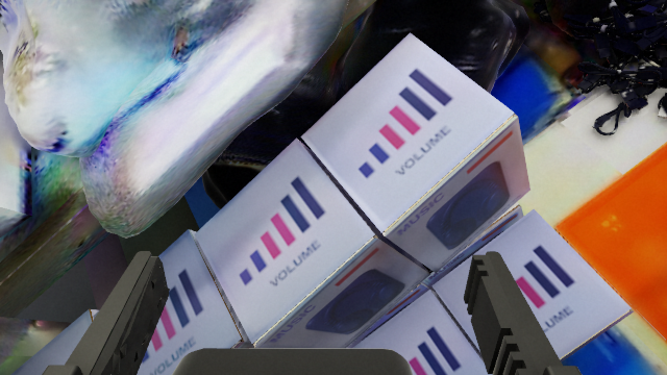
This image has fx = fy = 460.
sensor-to-heaped black cable located at [591, 69] distance - 0.569 meters
estimated 3D distance, the stacked box located at [424, 147] to the heaped black cable located at [591, 69] - 0.432 meters
camera depth of the surface at [335, 100] - 0.572 meters
camera proximity the surface at [373, 44] vs the surface at [50, 117] - the surface at [50, 117]
spatial distance the surface at [373, 44] to the surface at [50, 117] - 0.352 meters
sensor-to-stacked box located at [424, 147] distance - 0.257 meters
the surface at [42, 94] vs the surface at [501, 126] nearer camera - the surface at [501, 126]
